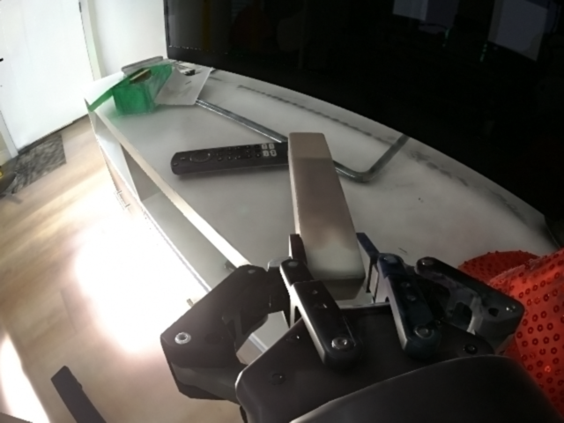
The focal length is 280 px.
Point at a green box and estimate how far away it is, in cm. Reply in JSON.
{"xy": [137, 102], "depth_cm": 45.1}
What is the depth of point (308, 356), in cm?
7.2
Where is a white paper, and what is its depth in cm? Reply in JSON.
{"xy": [189, 92], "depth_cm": 50.3}
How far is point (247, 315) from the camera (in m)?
0.121
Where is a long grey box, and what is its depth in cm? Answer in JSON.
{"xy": [334, 229], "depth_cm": 16.1}
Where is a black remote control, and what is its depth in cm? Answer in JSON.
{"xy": [256, 155], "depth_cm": 31.3}
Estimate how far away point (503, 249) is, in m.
0.231
